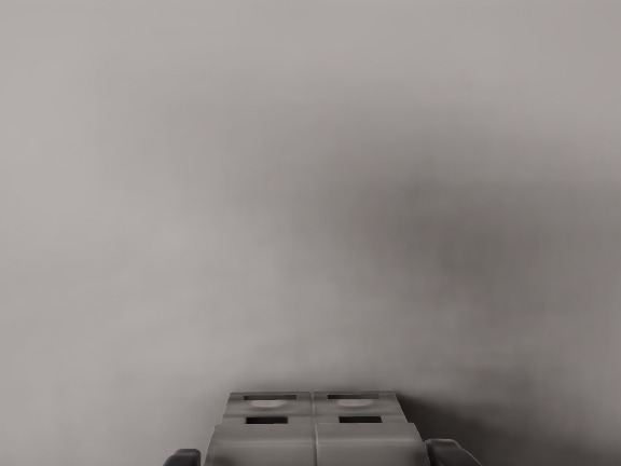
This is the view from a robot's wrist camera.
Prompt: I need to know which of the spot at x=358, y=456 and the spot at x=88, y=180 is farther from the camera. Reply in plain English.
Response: Of the pair the spot at x=358, y=456 and the spot at x=88, y=180, the one farther out is the spot at x=88, y=180.

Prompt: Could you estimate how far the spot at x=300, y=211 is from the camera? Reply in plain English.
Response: The camera's distance to the spot at x=300, y=211 comes out to 5.9 inches.

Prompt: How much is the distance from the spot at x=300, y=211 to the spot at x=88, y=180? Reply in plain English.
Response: The distance separating the spot at x=300, y=211 and the spot at x=88, y=180 is roughly 1.7 inches.

